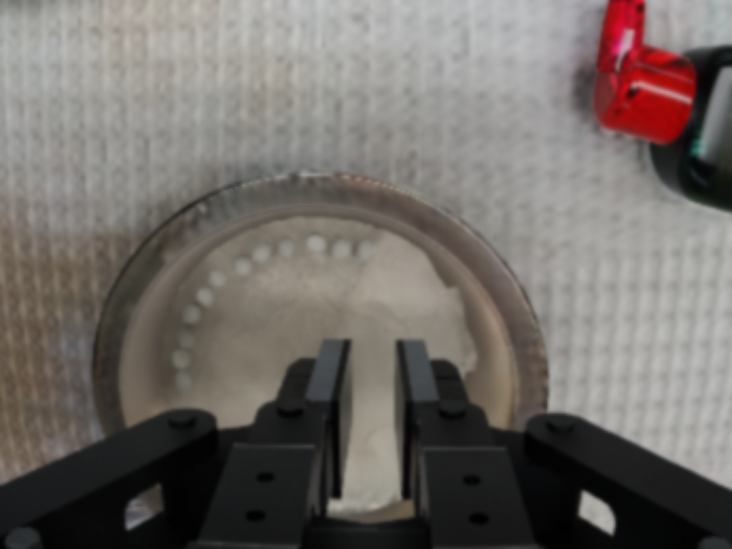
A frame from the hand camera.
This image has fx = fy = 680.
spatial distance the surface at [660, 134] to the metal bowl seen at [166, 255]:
146 millimeters
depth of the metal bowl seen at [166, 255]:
180 millimeters
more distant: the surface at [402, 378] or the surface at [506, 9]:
the surface at [506, 9]
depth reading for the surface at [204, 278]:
202 millimeters
